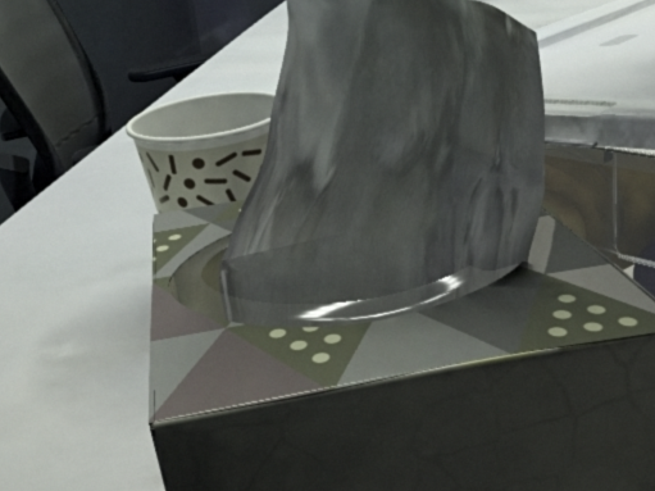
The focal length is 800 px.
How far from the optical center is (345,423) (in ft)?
0.518

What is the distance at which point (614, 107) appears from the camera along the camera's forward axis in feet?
0.999

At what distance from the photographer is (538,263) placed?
0.641ft

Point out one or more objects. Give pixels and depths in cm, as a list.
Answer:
- white tissue (427,140): 18.4 cm

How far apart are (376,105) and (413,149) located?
0.013 m

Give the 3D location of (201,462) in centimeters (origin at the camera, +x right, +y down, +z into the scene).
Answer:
(-2.5, 4.3, 15.5)

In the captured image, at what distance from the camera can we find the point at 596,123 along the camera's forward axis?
303 millimetres

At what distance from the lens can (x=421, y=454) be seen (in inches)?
6.47

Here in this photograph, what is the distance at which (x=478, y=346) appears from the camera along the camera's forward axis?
0.163m

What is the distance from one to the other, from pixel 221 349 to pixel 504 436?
6.3 centimetres

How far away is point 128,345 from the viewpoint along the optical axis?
0.435 m

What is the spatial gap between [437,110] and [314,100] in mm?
28

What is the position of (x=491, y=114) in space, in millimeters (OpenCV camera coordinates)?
(36, -29, 180)

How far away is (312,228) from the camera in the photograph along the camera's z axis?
18.8 centimetres
